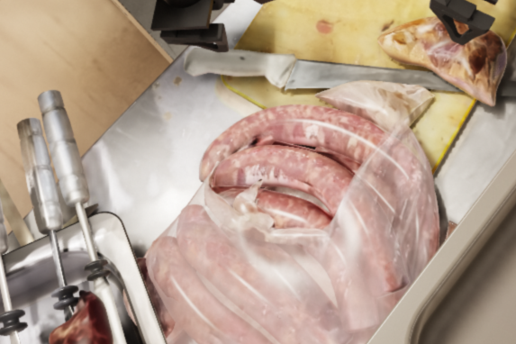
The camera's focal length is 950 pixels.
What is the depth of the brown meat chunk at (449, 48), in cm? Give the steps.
Actual size ≈ 13.5 cm
Endpoints: (400, 25), (503, 74)
Apparent size = √((503 - 400)² + (74 - 25)²) = 114 px
Depth = focal length · actual size / apparent size = 950 · 13.5 / 114 = 112.5 cm
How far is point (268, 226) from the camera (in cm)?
105.1
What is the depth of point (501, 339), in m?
0.89
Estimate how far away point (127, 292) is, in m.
1.03
